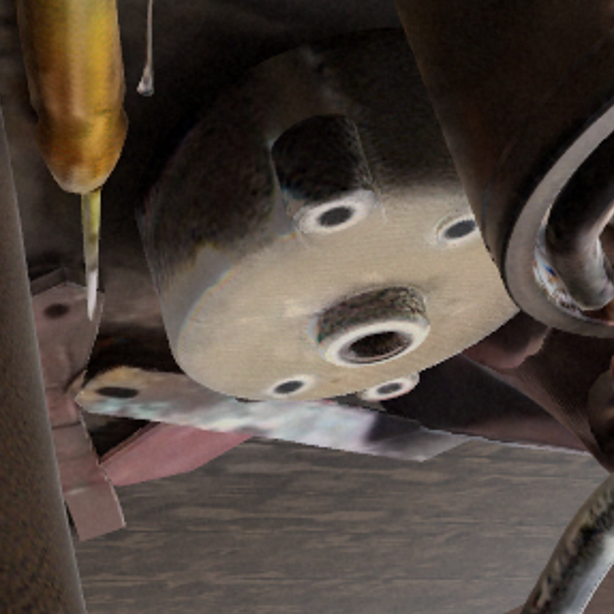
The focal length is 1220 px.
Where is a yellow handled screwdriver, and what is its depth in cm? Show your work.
Position in the image: (78, 110)
Endpoints: (34, 136), (125, 131)
Span in the image = sqrt((125 - 34)**2 + (136 - 131)**2) = 91 px
True span ~ 1.6 cm
Distance from the camera = focal length * true span / span in the image = 1220 * 1.6 / 91 = 21.5 cm
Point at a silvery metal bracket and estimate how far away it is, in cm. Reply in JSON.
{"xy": [272, 416], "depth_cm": 34.0}
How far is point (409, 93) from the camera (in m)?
0.219
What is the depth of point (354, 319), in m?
0.234
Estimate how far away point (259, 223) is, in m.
0.217
